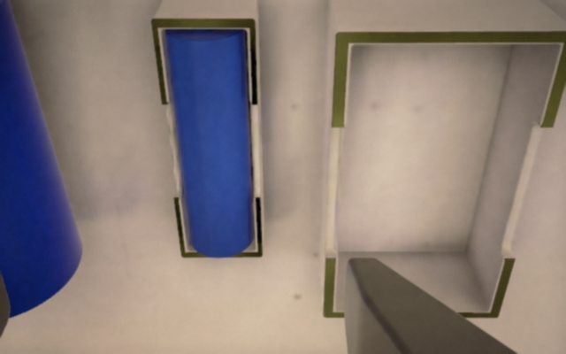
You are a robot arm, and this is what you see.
the thin blue cylinder at 210,215 depth from viewpoint (cm)	12
distance camera to the point at 115,331 (cm)	16
range to the point at 71,261 (cm)	12
the point at 291,125 distance from viewpoint (cm)	13
camera-to-point at 260,346 distance (cm)	16
the point at 240,83 depth estimate (cm)	11
camera range to the point at 6,218 (cm)	11
the point at 393,121 depth from viewpoint (cm)	12
